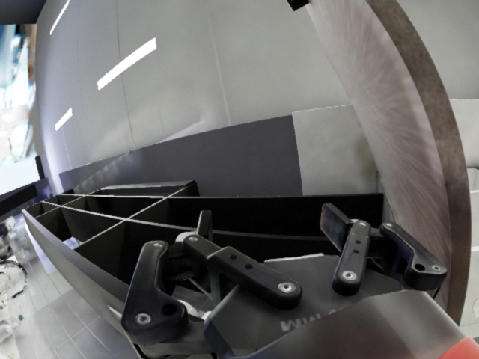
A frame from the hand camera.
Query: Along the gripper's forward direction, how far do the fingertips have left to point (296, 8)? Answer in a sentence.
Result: The forward offset of point (296, 8) from the gripper's fingertips along the tool axis is 190 millimetres.
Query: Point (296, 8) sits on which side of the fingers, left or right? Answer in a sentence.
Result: In the photo, point (296, 8) is found to the right of the gripper.
